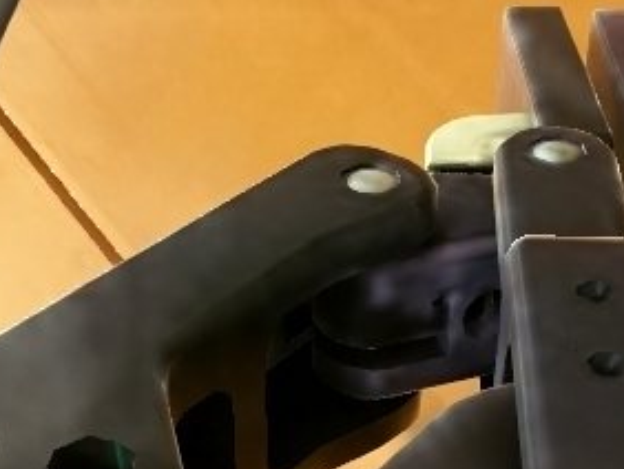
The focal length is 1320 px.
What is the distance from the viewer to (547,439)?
8.4 centimetres

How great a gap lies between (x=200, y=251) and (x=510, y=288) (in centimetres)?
2.6

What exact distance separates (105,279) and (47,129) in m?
0.170

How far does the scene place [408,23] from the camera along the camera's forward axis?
0.289 metres

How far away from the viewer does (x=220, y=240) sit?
0.365ft

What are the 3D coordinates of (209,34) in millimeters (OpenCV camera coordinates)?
(-22, -43, 285)

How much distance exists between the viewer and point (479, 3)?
0.293 m

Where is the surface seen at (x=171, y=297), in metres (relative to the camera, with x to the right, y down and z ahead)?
(-0.011, 0.005, 0.104)

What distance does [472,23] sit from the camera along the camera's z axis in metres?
0.290

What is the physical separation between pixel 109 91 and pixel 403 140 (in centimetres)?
6.2

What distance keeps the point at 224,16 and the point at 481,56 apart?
5.6cm

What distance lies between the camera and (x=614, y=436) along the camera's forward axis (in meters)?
0.084

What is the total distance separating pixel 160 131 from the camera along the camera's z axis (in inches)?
10.67

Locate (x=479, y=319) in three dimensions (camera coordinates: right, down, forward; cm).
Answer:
(1.6, 0.8, 13.0)

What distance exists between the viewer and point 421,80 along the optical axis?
0.923ft

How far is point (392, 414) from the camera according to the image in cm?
12.7
